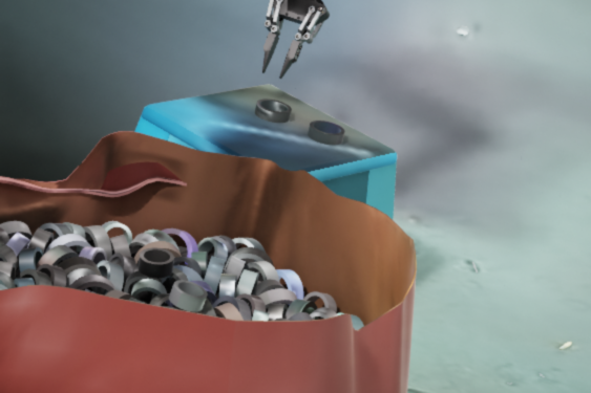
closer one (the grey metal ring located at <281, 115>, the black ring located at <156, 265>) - The black ring.
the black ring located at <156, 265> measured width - 4 cm.
